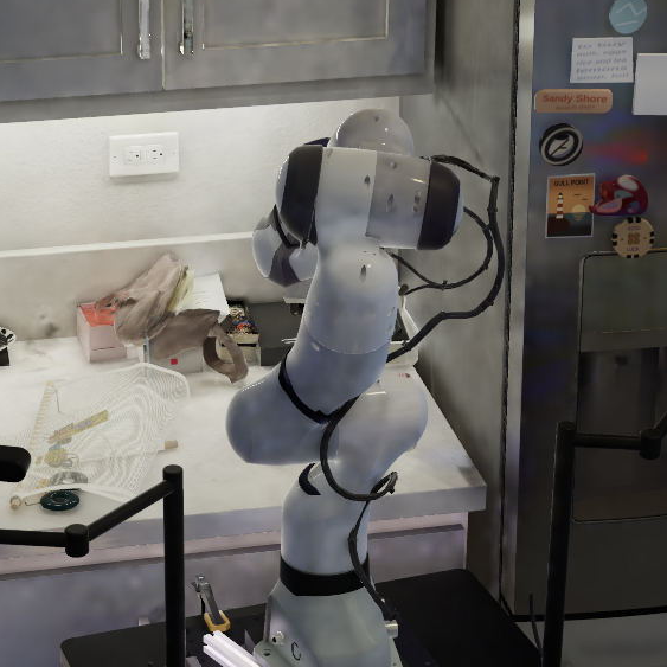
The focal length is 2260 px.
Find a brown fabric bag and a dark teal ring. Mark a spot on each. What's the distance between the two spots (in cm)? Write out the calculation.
Brown fabric bag: pixel (168, 329), depth ≈ 353.8 cm
Dark teal ring: pixel (44, 499), depth ≈ 320.1 cm
Offset in the image plane ≈ 28.7 cm
Depth offset = 353.8 − 320.1 = 33.7 cm
Straight-line distance = √(offset in the image plane² + depth offset²) = √(28.7² + 33.7²) = 44.3 cm
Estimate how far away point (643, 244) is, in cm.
303.9
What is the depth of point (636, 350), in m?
3.19
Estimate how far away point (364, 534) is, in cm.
287.5
